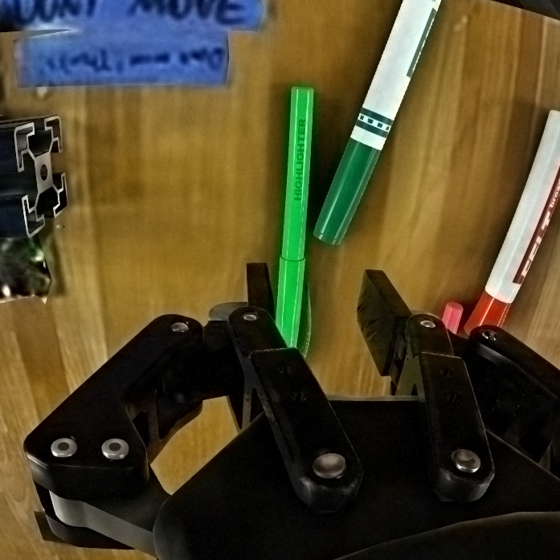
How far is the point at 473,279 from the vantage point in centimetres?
22.6

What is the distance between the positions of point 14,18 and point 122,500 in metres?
0.201

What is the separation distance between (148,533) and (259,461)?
0.024 metres

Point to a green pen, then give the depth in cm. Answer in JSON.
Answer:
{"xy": [294, 201], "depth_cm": 19.8}

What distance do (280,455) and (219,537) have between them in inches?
0.85

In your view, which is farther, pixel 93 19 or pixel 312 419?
pixel 93 19

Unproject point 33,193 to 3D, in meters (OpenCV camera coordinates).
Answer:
(-0.098, -0.036, 0.172)

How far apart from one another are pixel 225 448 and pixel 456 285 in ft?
0.572

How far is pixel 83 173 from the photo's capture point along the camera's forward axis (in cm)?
20.0

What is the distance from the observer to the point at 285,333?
22.3cm

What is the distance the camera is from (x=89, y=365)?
0.243 meters

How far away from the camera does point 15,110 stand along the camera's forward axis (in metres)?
0.185

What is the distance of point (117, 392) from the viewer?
0.092 metres

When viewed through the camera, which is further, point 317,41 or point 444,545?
point 317,41

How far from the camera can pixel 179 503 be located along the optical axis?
0.235 ft

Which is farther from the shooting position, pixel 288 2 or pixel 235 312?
pixel 288 2

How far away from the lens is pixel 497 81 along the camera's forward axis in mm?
186

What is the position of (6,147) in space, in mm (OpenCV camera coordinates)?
(-98, -50, 150)
